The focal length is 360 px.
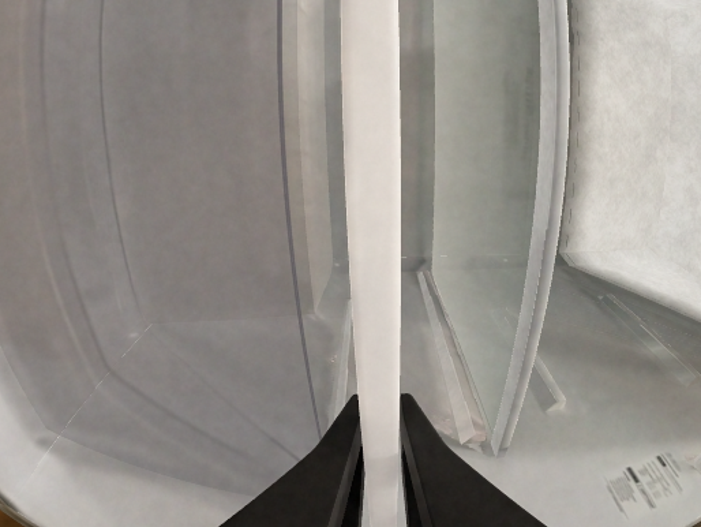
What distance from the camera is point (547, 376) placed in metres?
0.26

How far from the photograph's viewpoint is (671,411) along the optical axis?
194mm

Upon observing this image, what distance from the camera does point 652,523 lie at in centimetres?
12.0

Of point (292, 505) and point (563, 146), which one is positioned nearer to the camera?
point (292, 505)

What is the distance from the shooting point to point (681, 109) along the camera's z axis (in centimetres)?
36.5

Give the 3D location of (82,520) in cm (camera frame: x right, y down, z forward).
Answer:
(-18.6, 17.2, 14.9)

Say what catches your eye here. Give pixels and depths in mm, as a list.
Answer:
- white strip (382,305): 52 mm
- clear panel (506,118): 184 mm

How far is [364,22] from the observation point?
0.04 m

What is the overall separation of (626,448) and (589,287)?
0.28 meters

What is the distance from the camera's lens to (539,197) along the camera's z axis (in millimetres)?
146

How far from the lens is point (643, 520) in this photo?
0.12 meters

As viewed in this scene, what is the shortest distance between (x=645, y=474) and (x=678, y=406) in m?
0.09

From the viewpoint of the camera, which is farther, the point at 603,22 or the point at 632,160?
the point at 632,160

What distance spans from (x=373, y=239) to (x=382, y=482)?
5.7 centimetres

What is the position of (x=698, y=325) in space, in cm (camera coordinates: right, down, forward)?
(42.5, 8.2, 28.4)

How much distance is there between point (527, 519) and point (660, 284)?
1.831ft

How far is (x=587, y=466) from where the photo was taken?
178 mm

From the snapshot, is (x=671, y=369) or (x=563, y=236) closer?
(x=671, y=369)
